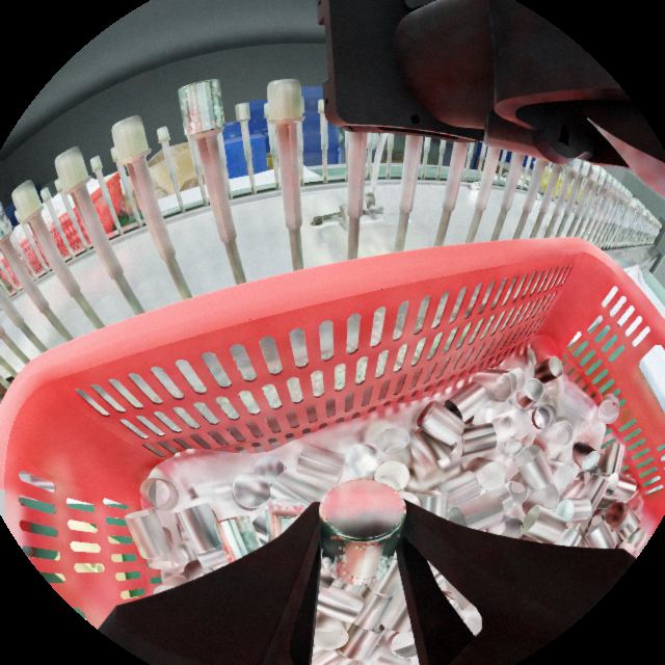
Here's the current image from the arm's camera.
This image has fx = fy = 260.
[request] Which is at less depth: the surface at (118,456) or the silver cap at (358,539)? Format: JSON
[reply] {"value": "silver cap at (358,539)"}
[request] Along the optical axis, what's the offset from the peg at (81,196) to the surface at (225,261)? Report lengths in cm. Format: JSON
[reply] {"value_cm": 22.1}
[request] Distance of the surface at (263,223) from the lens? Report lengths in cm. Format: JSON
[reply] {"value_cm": 39.1}
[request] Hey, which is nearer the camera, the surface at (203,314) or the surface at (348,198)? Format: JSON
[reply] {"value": "surface at (203,314)"}
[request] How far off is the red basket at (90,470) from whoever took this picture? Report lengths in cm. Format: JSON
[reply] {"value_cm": 10.5}
